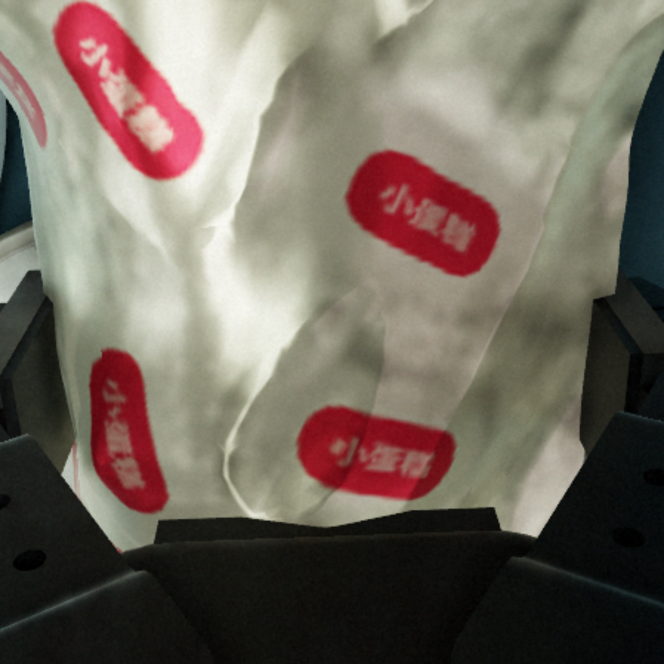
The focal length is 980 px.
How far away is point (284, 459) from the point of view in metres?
0.116

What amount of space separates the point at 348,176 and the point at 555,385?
0.148 feet

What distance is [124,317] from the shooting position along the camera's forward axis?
11.7 cm

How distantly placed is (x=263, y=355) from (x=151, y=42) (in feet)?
0.120

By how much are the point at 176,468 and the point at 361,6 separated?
0.187 feet

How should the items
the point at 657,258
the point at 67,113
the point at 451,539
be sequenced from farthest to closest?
the point at 657,258, the point at 67,113, the point at 451,539

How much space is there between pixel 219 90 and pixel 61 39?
1.8 cm

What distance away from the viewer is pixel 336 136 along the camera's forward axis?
0.105 m

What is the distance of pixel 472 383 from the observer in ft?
0.398

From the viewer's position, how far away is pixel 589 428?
5.30 inches

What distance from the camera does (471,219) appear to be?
11.5 centimetres

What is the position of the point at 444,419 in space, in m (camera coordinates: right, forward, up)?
(0.014, 0.120, -0.011)

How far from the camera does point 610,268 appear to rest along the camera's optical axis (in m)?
0.129

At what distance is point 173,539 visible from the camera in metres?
0.089

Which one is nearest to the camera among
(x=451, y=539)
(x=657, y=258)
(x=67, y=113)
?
(x=451, y=539)

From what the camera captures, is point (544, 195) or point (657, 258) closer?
point (544, 195)

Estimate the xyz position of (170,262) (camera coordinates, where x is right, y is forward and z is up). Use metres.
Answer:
(-0.018, 0.110, 0.008)

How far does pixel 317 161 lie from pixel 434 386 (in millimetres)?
31

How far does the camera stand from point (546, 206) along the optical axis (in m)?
0.118

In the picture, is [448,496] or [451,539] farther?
[448,496]

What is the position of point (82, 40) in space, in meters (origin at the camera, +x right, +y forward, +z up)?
(-0.026, 0.102, 0.031)

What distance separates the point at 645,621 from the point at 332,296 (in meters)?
0.055
